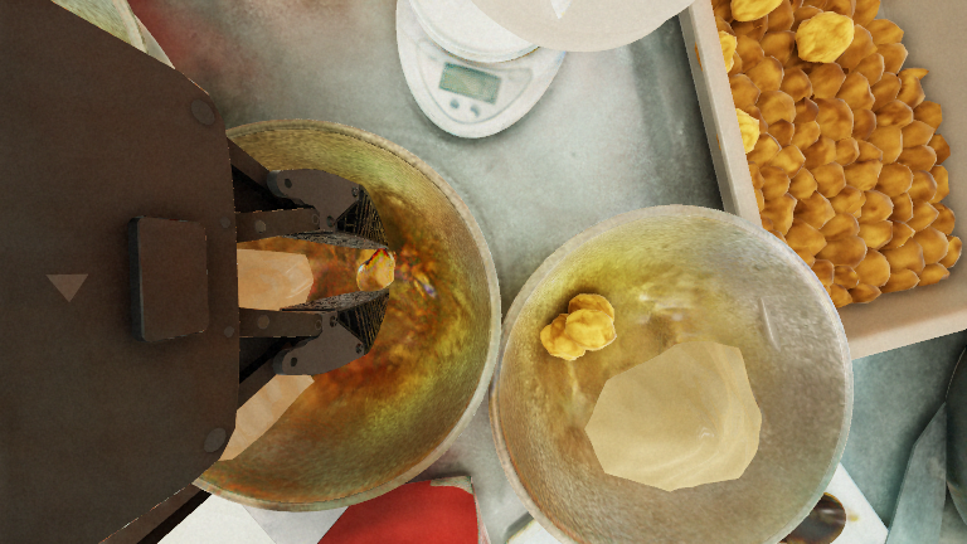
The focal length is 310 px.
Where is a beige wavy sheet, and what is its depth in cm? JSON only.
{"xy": [669, 399], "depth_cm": 16.7}
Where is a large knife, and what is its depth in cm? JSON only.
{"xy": [929, 451], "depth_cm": 24.2}
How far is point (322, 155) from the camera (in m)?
0.177
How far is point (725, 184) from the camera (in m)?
0.224
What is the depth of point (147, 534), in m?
0.413
